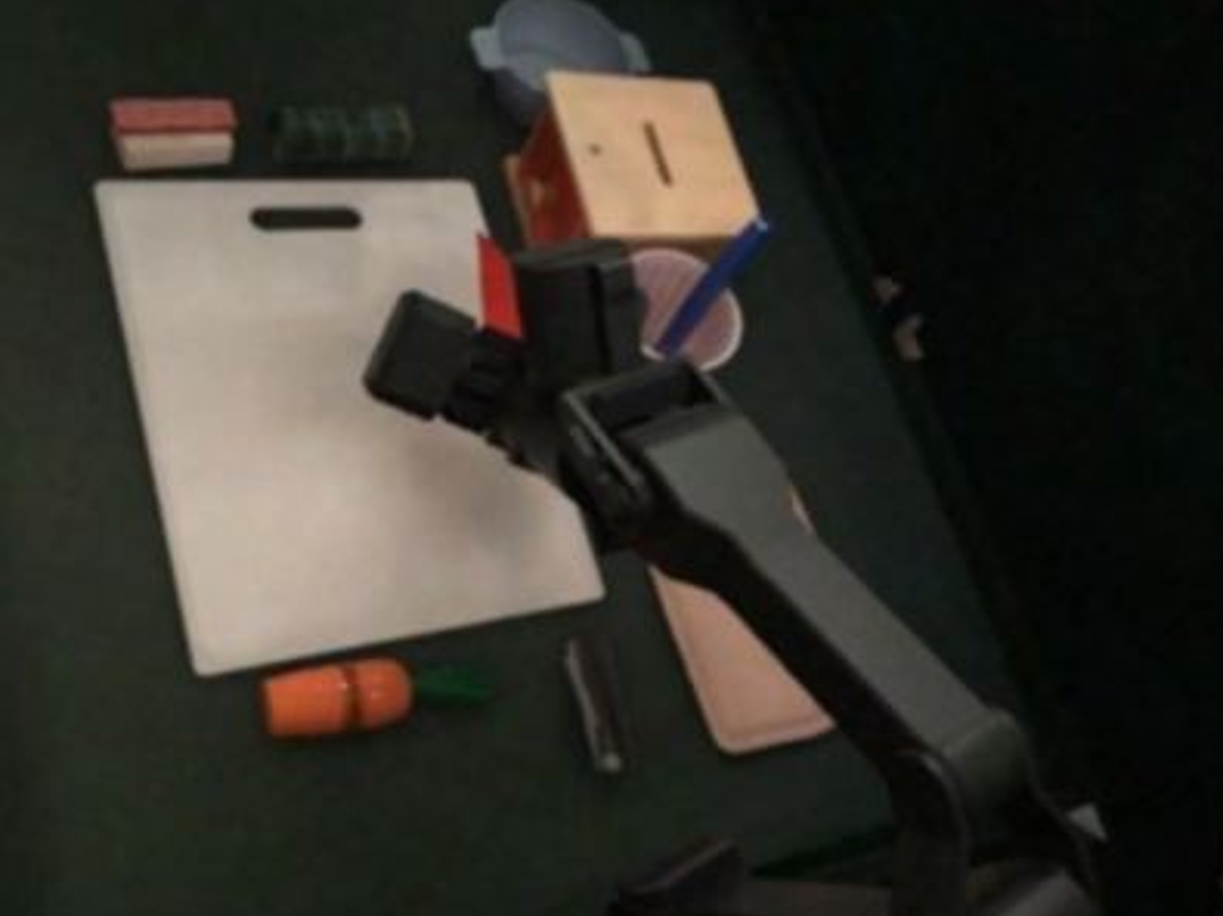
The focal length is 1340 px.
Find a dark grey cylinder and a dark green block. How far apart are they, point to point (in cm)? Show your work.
Dark grey cylinder: at (608, 759), depth ≈ 88.2 cm
Dark green block: at (335, 140), depth ≈ 100.5 cm
Offset in the image plane ≈ 48.9 cm
Depth offset = 100.5 - 88.2 = 12.3 cm
Distance = √(offset in the image plane² + depth offset²) = √(48.9² + 12.3²) = 50.4 cm
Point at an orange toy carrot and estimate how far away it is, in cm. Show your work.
Position in the image: (360, 685)
Opposite edges: (263, 709), (482, 677)
Size in pixels = √((482 - 263)² + (709 - 677)²) = 221 px
True size ≈ 13.8 cm
Distance from the camera = focal length · true size / size in pixels = 1340 · 13.8 / 221 = 83.7 cm
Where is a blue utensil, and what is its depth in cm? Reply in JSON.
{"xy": [735, 261], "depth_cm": 96.7}
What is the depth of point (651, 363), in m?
0.641
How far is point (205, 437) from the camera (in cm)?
88.4
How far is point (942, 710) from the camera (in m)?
0.535
